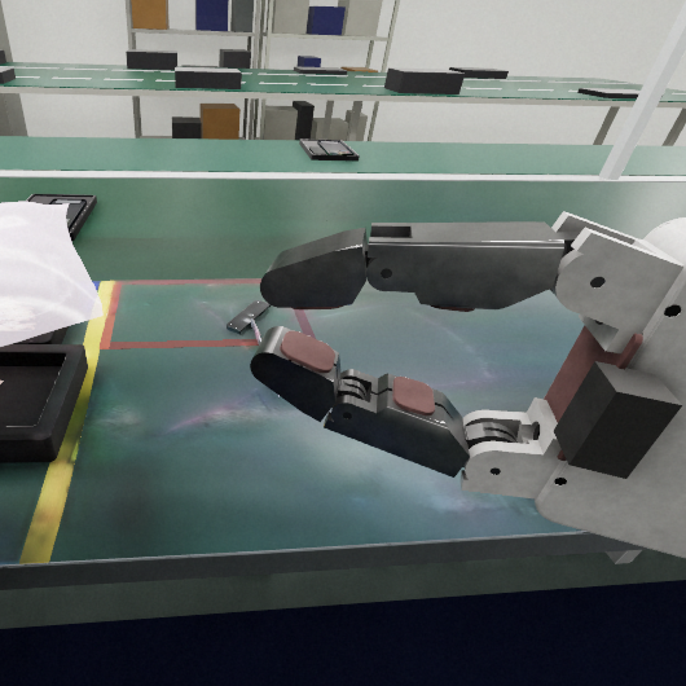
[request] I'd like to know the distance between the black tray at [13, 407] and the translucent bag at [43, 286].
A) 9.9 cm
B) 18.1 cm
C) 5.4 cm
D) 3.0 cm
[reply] B
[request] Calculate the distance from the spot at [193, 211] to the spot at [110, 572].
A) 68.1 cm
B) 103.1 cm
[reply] A
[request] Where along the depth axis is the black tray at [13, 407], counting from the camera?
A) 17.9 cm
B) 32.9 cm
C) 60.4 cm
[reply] B
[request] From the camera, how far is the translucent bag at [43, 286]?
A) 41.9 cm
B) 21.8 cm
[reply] B
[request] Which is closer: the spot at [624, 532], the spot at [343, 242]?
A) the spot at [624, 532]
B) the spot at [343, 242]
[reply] B
